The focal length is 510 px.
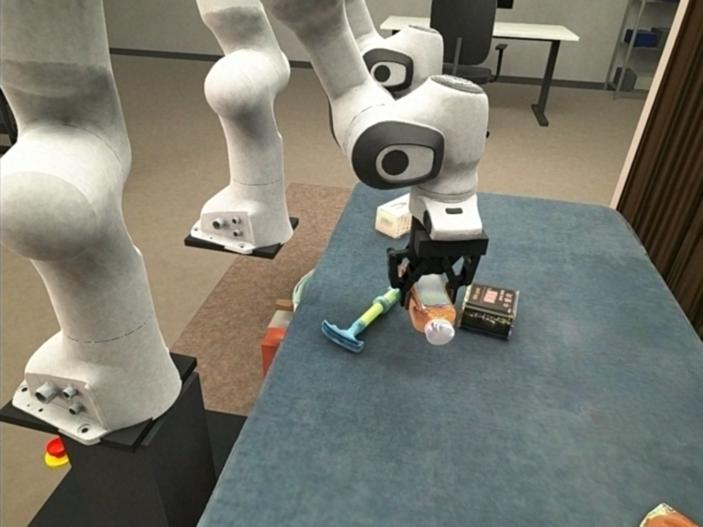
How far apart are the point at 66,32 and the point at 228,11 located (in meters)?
0.47

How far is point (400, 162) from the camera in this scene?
595 millimetres

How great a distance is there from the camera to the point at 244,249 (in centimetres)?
106.5

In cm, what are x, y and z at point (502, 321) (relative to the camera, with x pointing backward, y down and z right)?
(-84.7, 9.7, 25.1)

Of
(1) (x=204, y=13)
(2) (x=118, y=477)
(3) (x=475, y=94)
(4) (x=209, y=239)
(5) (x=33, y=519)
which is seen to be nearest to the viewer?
(3) (x=475, y=94)

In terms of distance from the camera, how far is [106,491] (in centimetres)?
75.2

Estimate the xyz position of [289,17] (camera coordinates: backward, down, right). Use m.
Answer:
(-0.518, -0.251, -0.063)

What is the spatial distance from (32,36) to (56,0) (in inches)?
1.45

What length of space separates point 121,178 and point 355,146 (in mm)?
263

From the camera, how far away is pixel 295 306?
1.25 meters

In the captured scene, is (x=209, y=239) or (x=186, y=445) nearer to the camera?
(x=186, y=445)

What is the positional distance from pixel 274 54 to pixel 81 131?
52.3 cm

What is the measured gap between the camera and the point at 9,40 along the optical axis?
435mm

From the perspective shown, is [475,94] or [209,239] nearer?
[475,94]

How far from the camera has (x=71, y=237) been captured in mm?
468

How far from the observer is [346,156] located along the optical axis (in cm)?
64.0

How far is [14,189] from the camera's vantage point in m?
0.44
